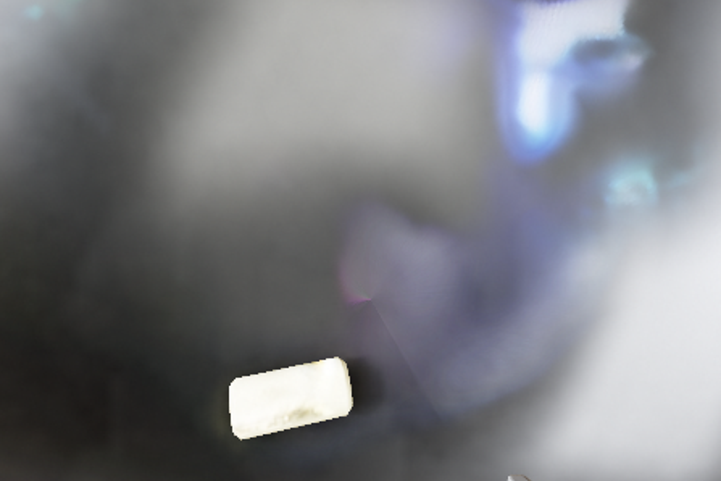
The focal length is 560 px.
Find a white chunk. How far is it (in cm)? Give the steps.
Location: (333, 397)
Edges: (230, 410), (349, 385)
Size in the image = sqrt((349 - 230)**2 + (410 - 385)**2) = 122 px
True size ~ 4.0 cm
Distance from the camera = focal length * true size / size in the image = 560 * 4.0 / 122 = 18.4 cm
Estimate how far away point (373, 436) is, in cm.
20.9
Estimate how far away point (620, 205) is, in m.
0.197
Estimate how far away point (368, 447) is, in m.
0.208
